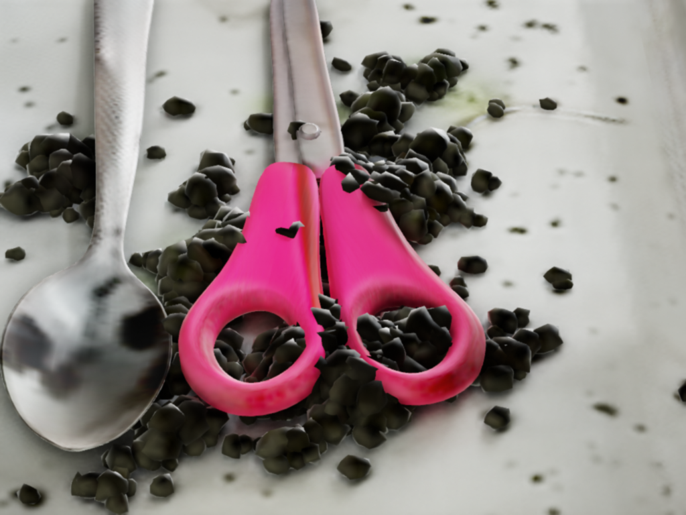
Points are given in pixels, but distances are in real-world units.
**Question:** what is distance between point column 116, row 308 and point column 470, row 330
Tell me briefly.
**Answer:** ~0.074 m

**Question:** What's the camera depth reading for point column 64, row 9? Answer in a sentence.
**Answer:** Its depth is about 0.463 m.

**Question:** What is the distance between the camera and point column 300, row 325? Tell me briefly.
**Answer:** Maybe 0.383 m.

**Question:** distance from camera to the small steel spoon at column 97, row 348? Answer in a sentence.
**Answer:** That's 0.385 m.

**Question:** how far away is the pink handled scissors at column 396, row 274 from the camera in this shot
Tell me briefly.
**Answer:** 0.392 m or so.

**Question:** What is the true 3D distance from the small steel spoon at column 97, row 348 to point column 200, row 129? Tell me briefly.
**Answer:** Somewhere around 0.071 m.

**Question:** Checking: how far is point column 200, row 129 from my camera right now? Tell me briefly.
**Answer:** Roughly 0.434 m from the viewpoint.

